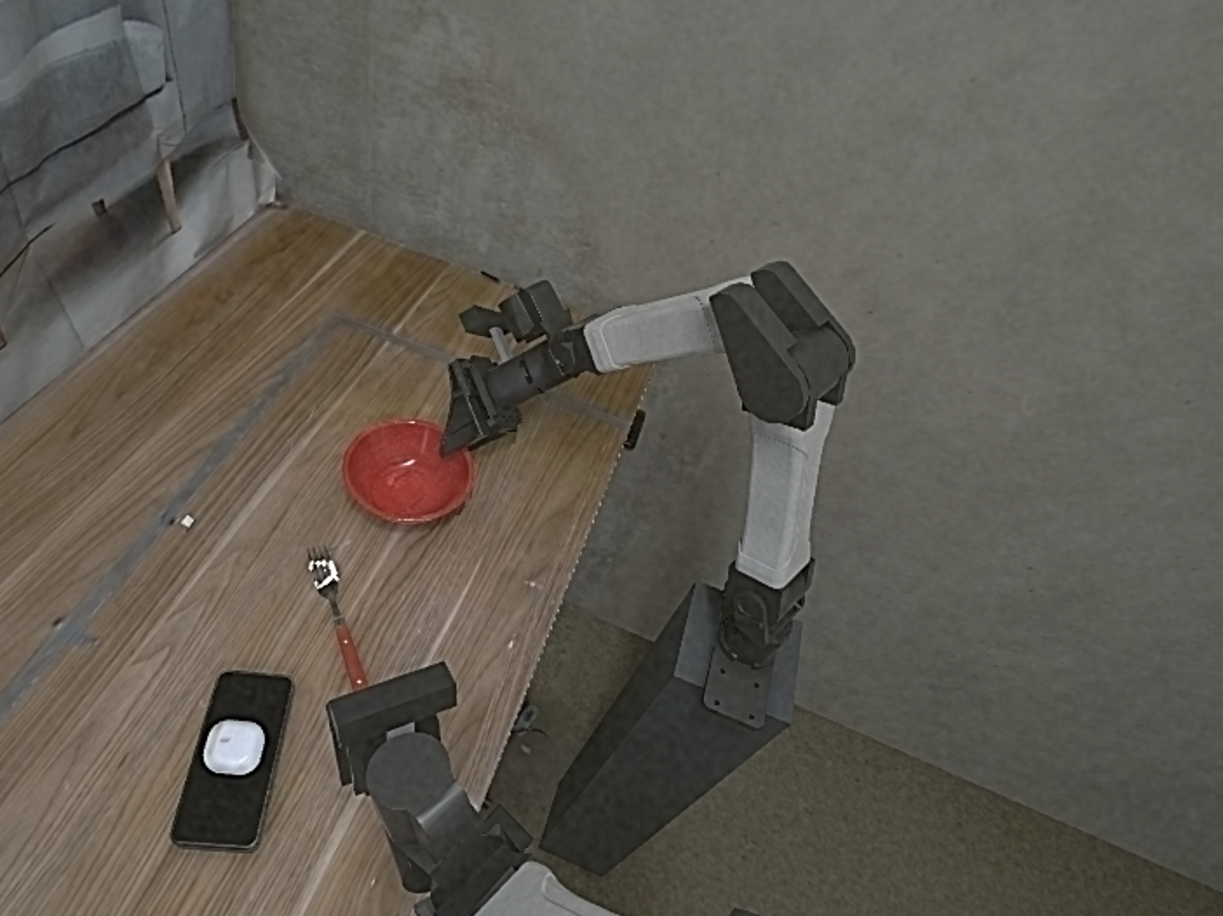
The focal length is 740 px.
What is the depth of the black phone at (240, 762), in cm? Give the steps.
Real size ≈ 8.2 cm
Edges: (193, 752), (276, 771)
Apparent size = √((276 − 193)² + (771 − 752)²) = 85 px
Distance from the camera = focal length × real size / apparent size = 740 × 8.2 / 85 = 71.4 cm
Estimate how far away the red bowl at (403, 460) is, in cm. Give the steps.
Real size ≈ 16.2 cm
Edges: (352, 442), (465, 498)
Apparent size = √((465 − 352)² + (498 − 442)²) = 126 px
Distance from the camera = focal length × real size / apparent size = 740 × 16.2 / 126 = 95.1 cm
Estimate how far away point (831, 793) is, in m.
1.68
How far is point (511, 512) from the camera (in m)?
0.96
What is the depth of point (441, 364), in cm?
111.7
